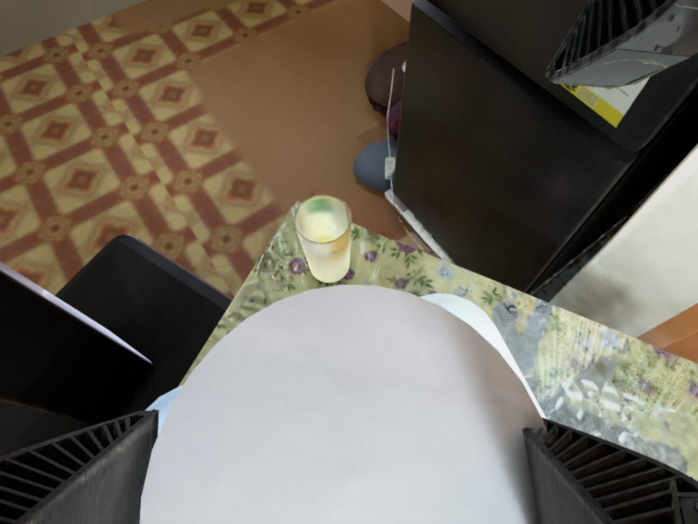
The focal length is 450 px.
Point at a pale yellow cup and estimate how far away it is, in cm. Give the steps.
Pixel: (321, 215)
Edges: (299, 238), (350, 238)
Apparent size = 350 - 299 = 51 px
Actual size ≈ 6.2 cm
Depth = focal length * actual size / apparent size = 450 * 6.2 / 51 = 54.7 cm
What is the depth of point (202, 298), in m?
1.080
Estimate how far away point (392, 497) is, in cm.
10.1
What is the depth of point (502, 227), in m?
1.070
